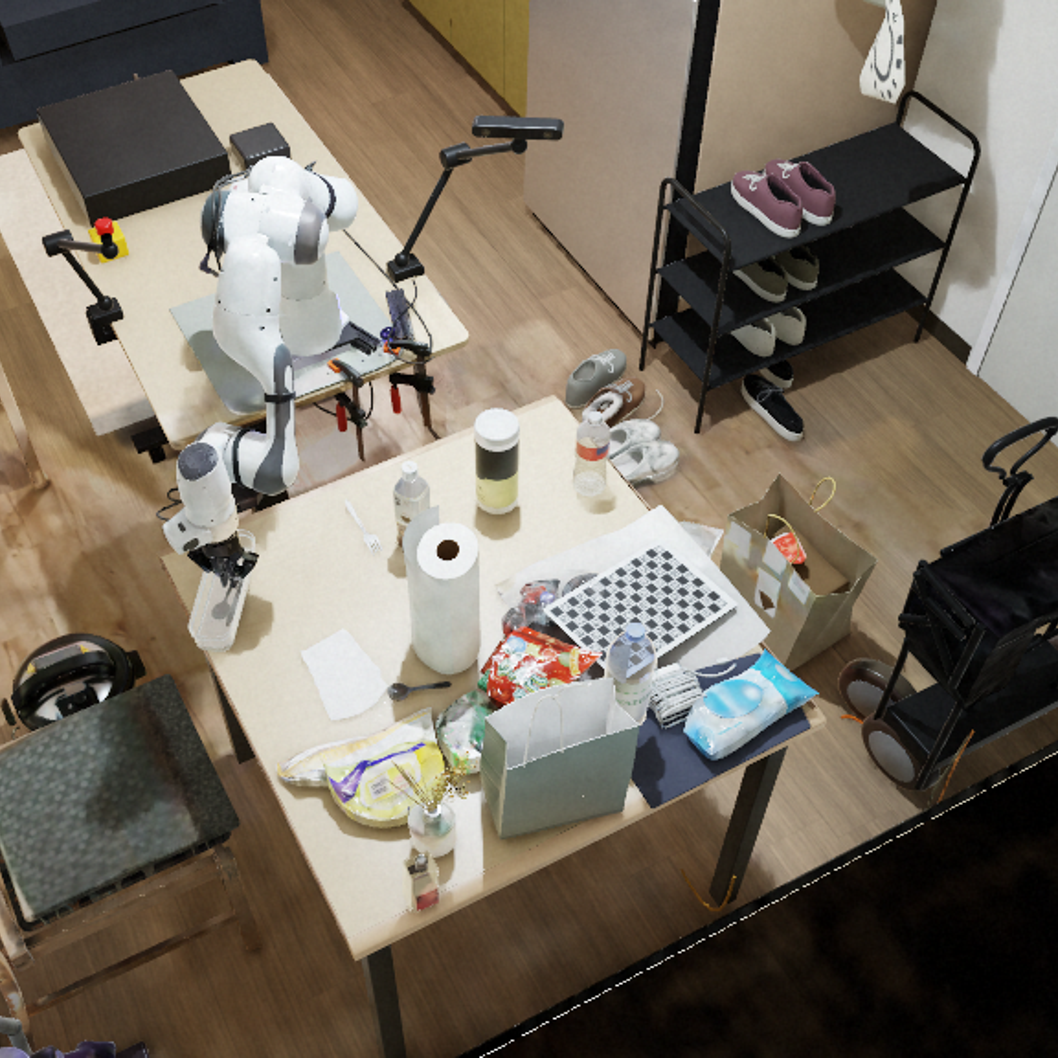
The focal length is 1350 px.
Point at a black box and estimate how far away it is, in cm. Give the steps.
Position in the image: (135, 168)
Opposite edges: (60, 169), (207, 123)
Span in pixels = sqrt((207 - 60)**2 + (169 - 123)**2) = 154 px
True span ~ 37.2 cm
Distance from the camera = focal length * true span / span in pixels = 1350 * 37.2 / 154 = 326.1 cm
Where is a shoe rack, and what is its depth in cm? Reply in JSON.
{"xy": [700, 280], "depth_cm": 364.6}
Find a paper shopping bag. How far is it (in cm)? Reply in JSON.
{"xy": [548, 750], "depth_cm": 222.1}
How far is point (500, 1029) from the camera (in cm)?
276.4
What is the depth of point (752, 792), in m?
2.52
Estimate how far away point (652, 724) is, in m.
2.33
